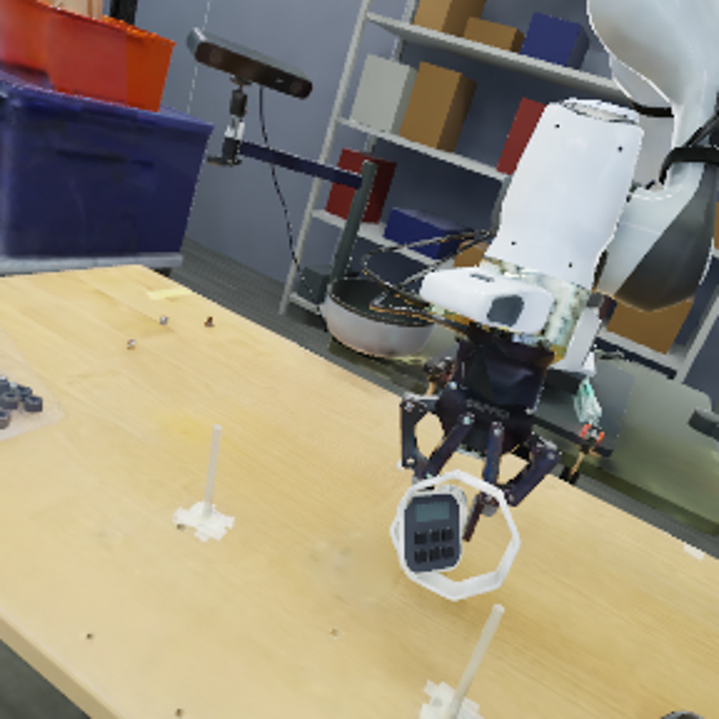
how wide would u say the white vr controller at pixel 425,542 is Just about 0.091 meters.
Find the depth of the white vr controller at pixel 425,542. 0.498 meters or so.
